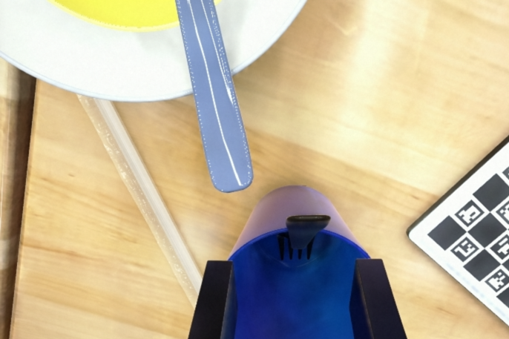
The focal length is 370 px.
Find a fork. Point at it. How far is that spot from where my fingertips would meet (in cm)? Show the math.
Where the fingertips would meet: at (294, 281), depth ~ 10.9 cm
Fork: at (219, 106), depth ~ 15.0 cm
Forward = object depth - fingertip depth = 15.0 - 10.9 = 4.1 cm
Right of the fingertips ~ -3.0 cm
Down from the fingertips ~ -6.4 cm
Total distance = sqrt(forward**2 + right**2 + down**2) = sqrt(4.1**2 + (-3.0)**2 + (-6.4)**2) = 8.2 cm
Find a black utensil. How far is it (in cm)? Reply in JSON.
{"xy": [295, 225], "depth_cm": 11.6}
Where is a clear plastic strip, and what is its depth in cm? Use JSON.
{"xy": [155, 209], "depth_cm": 25.1}
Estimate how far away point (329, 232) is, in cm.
16.1
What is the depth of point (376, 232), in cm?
26.7
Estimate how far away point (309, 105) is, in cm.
23.3
